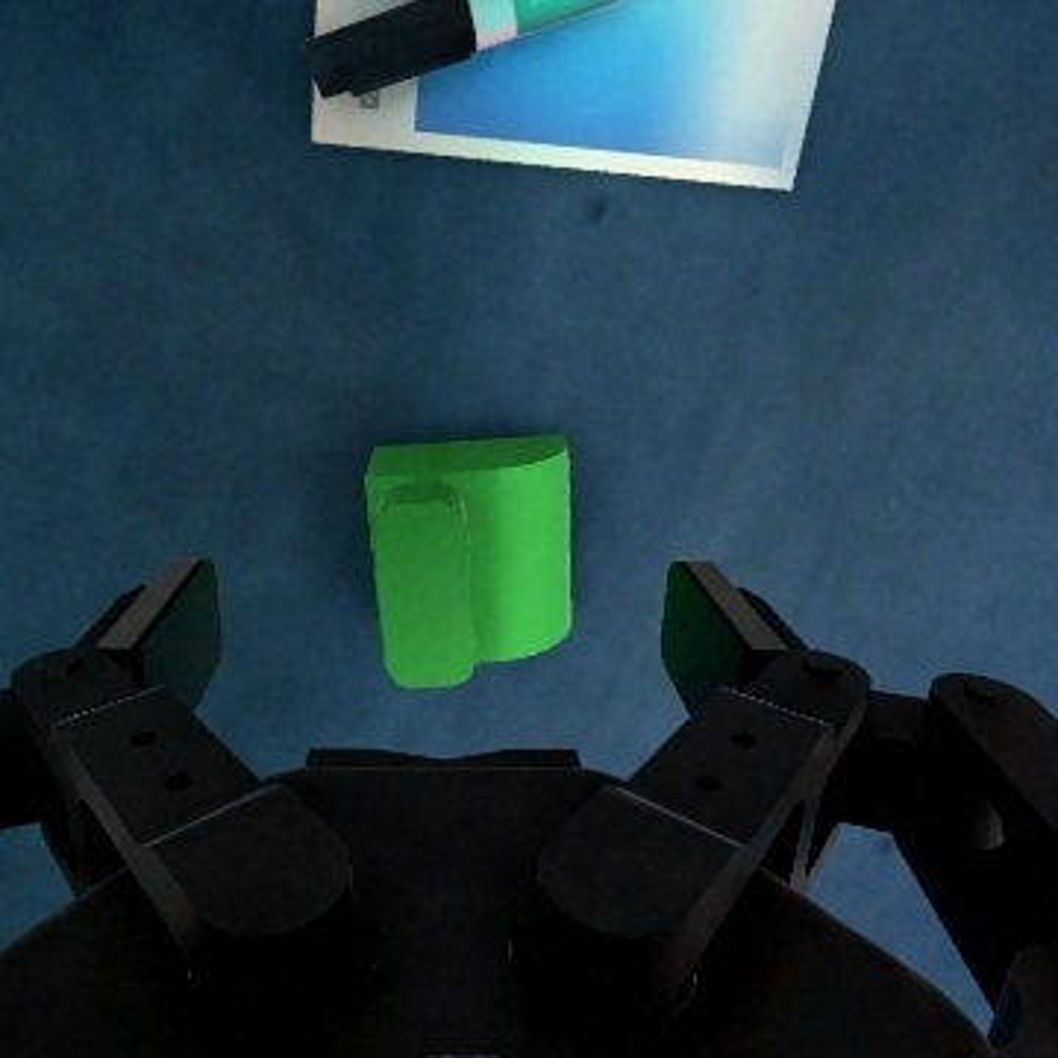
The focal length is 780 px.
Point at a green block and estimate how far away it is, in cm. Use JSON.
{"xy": [442, 603], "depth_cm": 22.0}
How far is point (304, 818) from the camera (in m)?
0.066
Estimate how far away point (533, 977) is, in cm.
6.0
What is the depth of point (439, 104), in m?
0.225
